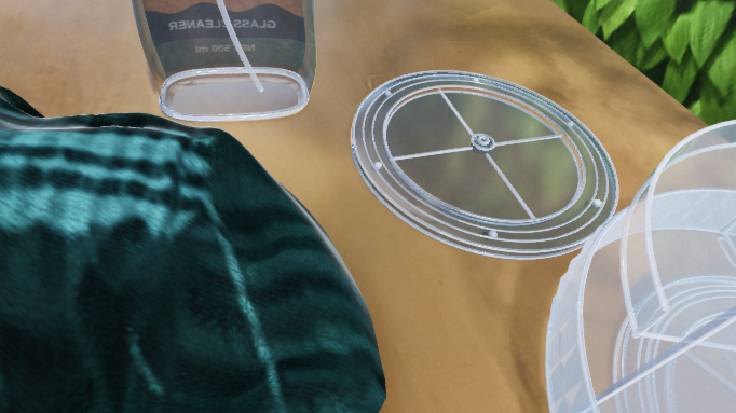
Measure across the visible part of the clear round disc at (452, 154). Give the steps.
True span ≈ 16.0 cm
Endpoints: (353, 121), (616, 209)
Span in pixels = sqrt((616 - 353)^2 + (209 - 121)^2) = 277 px
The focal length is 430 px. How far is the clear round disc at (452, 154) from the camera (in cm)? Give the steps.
Depth = focal length * true span / span in pixels = 430 * 16.0 / 277 = 24.8 cm
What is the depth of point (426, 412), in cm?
16.5
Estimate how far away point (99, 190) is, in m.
0.153
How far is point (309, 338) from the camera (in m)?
0.151
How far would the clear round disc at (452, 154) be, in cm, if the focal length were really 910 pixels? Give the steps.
Depth = focal length * true span / span in pixels = 910 * 16.0 / 277 = 52.6 cm
